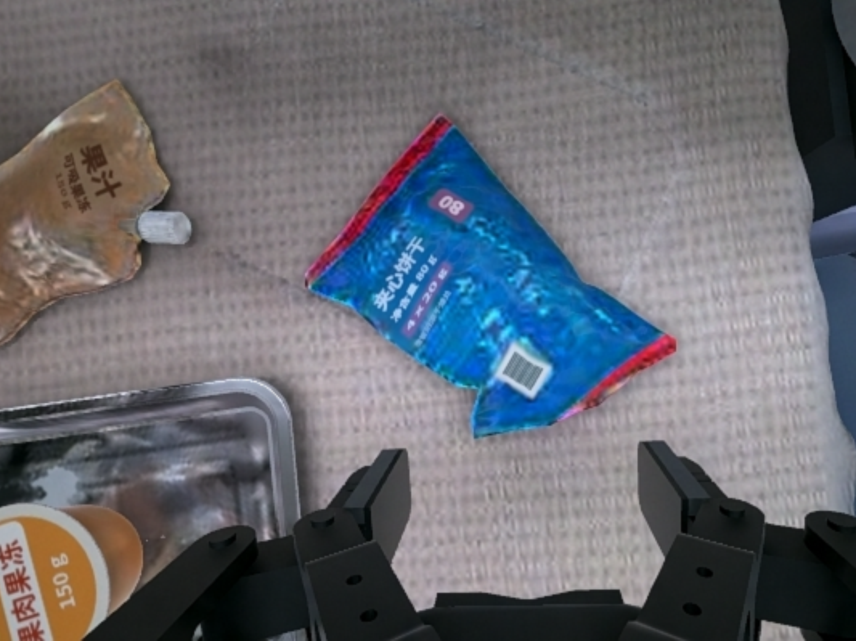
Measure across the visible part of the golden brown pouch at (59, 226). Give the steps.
Actual size ≈ 10.1 cm
Edge pixels: (20, 150), (94, 292)
Size in pixels = √((94 - 20)² + (292 - 150)²) = 160 px
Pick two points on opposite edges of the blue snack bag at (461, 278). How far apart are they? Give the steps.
Actual size ≈ 17.9 cm
Edge pixels: (369, 195), (600, 403)
Size in pixels = √((600 - 369)² + (403 - 195)²) = 311 px
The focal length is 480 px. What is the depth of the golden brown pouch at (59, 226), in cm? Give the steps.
Depth = focal length × actual size / size in pixels = 480 × 10.1 / 160 = 30.3 cm
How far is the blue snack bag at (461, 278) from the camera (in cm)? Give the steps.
Depth = focal length × actual size / size in pixels = 480 × 17.9 / 311 = 27.6 cm
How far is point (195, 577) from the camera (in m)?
0.087
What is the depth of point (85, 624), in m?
0.238
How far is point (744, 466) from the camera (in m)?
0.278
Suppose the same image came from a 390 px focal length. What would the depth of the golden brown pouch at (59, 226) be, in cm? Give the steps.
Depth = focal length × actual size / size in pixels = 390 × 10.1 / 160 = 24.6 cm
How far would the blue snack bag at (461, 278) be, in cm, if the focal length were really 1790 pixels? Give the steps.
Depth = focal length × actual size / size in pixels = 1790 × 17.9 / 311 = 103.0 cm
